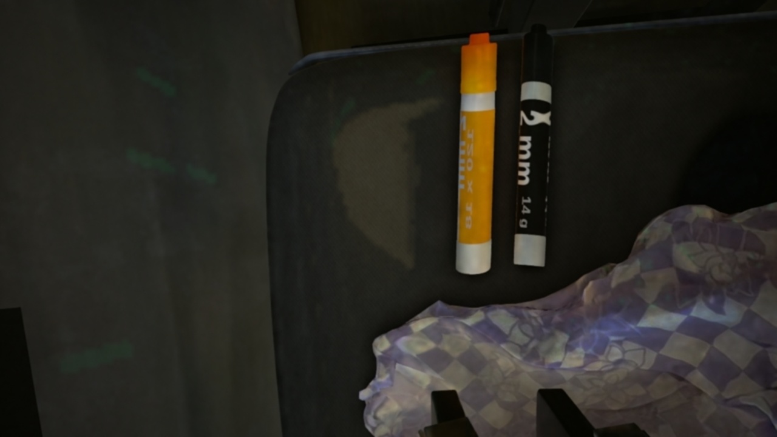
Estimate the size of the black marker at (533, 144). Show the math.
Actual span: about 12.3 cm
Opposite edges: (528, 265), (539, 23)
Span in the image = sqrt((539 - 528)^2 + (265 - 23)^2) = 242 px
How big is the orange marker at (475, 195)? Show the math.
Actual span: about 9.4 cm
Opposite edges: (473, 274), (478, 93)
Span in the image = sqrt((478 - 473)^2 + (274 - 93)^2) = 181 px
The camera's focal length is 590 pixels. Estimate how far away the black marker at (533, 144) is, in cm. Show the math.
Depth = focal length * actual span / span in the image = 590 * 12.3 / 242 = 30.0 cm
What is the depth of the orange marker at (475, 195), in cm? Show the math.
Depth = focal length * actual span / span in the image = 590 * 9.4 / 181 = 30.6 cm
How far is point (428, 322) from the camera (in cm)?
32.1
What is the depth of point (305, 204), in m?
0.337
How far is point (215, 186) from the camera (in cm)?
58.4
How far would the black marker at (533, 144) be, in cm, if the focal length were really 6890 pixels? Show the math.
Depth = focal length * actual span / span in the image = 6890 * 12.3 / 242 = 350.2 cm
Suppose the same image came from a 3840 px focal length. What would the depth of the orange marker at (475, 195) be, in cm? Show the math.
Depth = focal length * actual span / span in the image = 3840 * 9.4 / 181 = 199.4 cm
